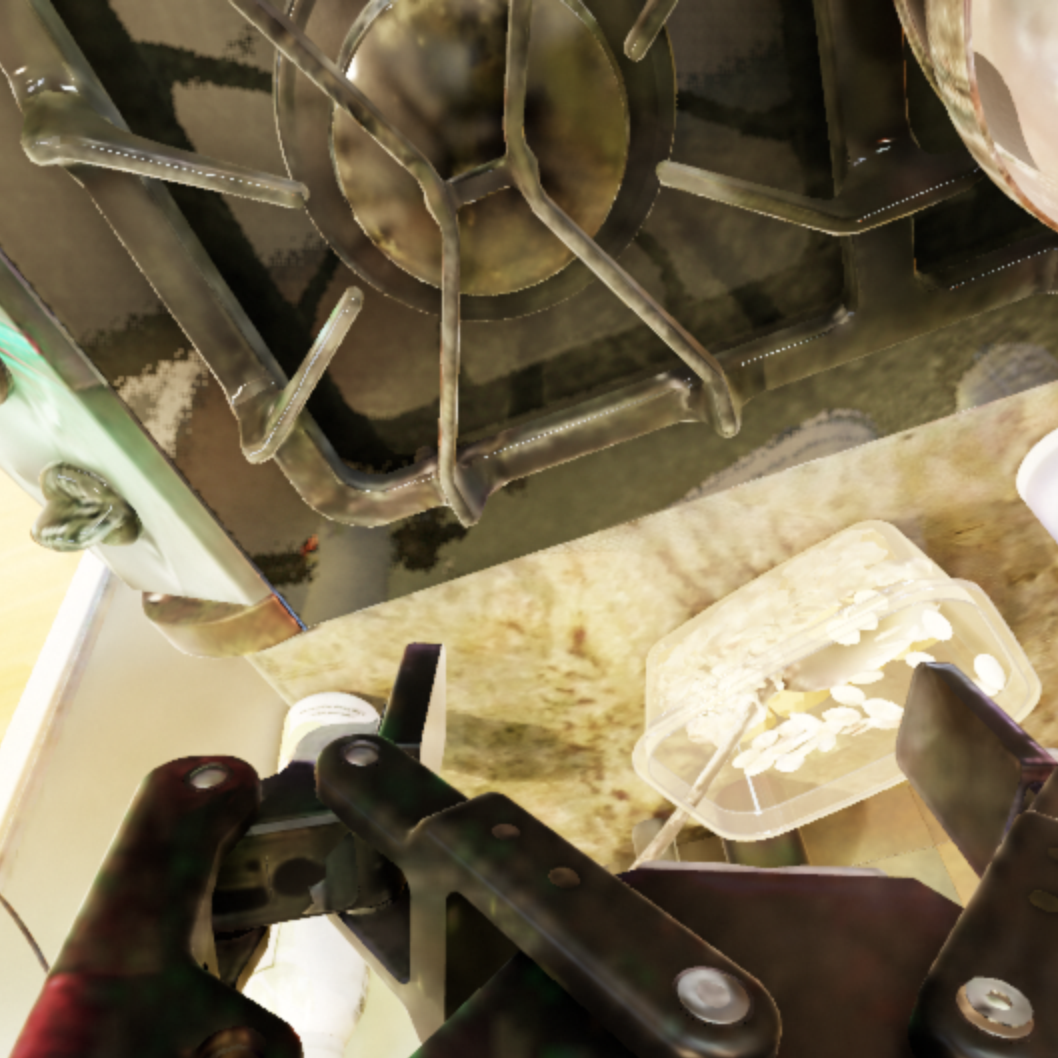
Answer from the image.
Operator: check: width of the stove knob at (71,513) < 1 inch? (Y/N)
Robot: N.
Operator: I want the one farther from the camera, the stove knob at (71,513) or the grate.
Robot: The stove knob.
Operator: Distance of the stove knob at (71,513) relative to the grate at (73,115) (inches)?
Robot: About 7.3 inches.
